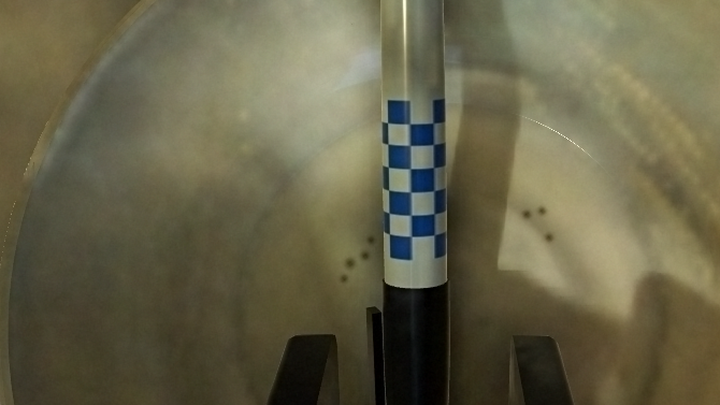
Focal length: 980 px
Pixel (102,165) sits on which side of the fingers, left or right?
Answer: left
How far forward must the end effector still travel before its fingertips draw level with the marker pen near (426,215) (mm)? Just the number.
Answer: 36
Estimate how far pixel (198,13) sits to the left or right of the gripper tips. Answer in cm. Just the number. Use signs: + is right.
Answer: -4.2
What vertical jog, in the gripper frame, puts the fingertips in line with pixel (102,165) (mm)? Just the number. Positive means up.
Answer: 22
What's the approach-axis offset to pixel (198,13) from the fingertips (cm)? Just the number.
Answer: 5.3
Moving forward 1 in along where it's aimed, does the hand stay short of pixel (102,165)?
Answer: Yes
